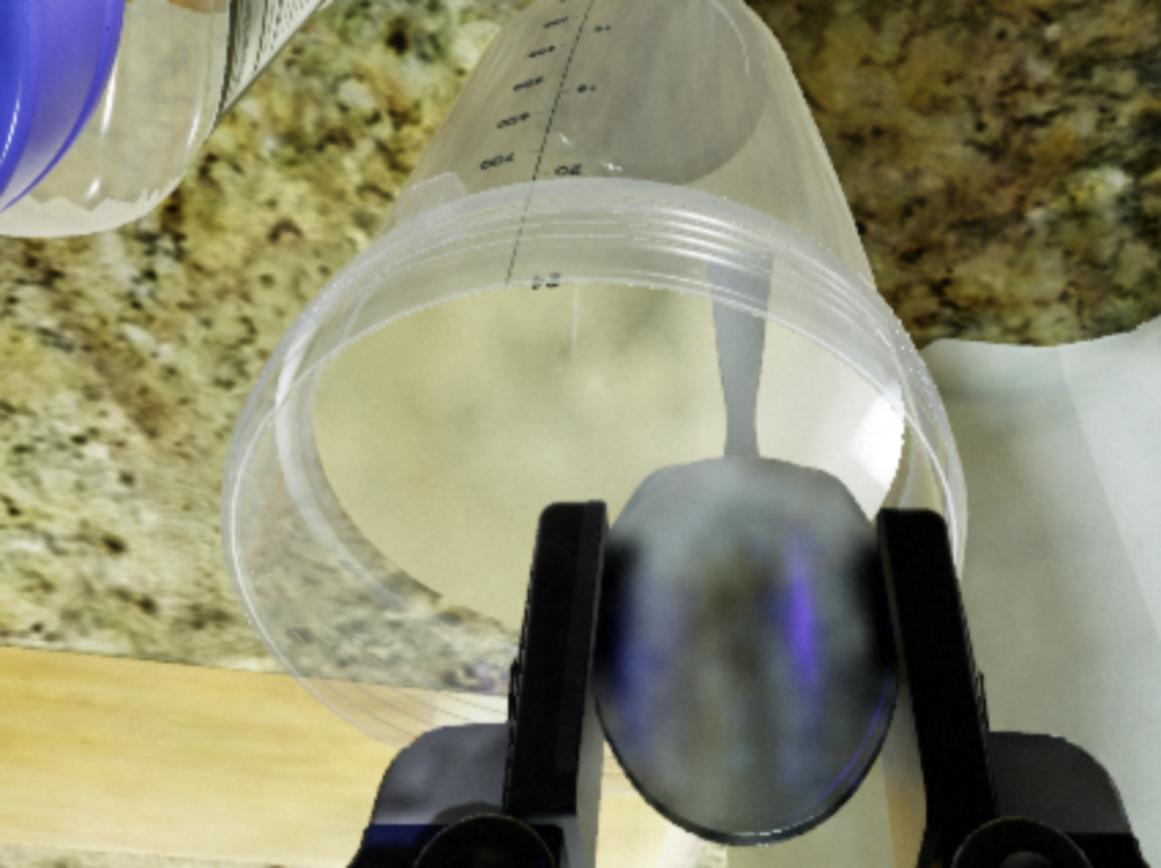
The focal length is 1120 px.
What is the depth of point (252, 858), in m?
0.672
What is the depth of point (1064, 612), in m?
0.286
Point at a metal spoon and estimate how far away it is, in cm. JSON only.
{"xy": [758, 751], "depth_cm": 10.0}
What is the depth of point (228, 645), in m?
0.439
